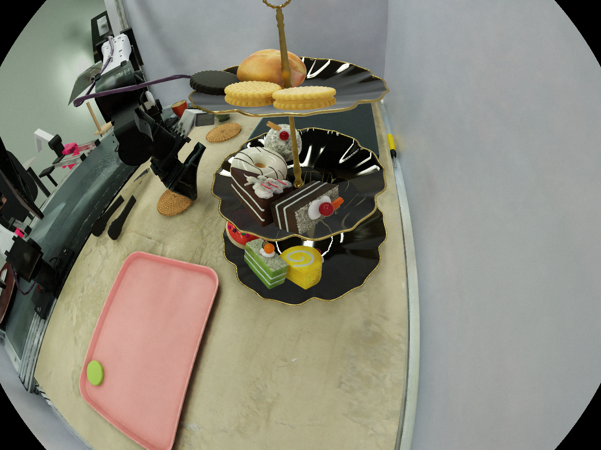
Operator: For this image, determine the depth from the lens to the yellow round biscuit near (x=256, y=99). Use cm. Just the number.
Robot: 15.6
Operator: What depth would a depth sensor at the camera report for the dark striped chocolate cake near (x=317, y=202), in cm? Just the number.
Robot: 20.9
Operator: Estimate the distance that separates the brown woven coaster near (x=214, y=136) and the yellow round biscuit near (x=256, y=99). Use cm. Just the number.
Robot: 53.1
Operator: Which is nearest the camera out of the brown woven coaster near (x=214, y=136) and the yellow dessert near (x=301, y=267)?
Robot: yellow dessert
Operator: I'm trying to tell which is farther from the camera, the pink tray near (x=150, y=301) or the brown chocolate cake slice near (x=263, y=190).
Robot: pink tray
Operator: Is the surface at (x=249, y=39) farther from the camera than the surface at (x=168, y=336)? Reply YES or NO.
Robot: YES
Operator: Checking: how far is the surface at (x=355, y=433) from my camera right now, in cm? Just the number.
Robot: 19.6
